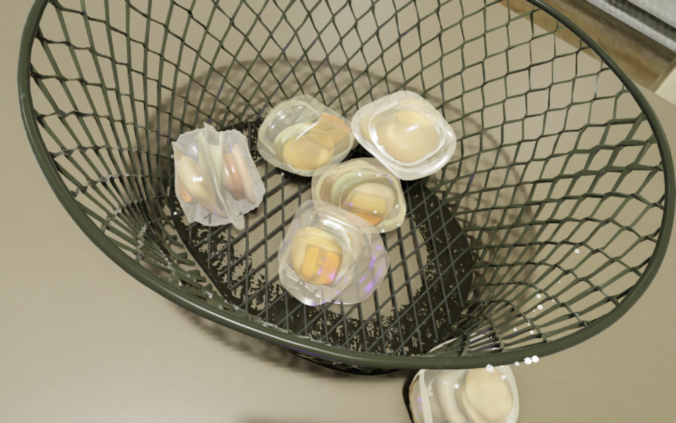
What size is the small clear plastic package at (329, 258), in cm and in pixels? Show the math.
True span ≈ 4.7 cm
Edges: (285, 236), (380, 284)
Span in the image = √((380 - 285)² + (284 - 236)²) = 106 px
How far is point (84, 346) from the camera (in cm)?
19.8
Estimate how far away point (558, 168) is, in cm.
31.0
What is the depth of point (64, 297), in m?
0.205
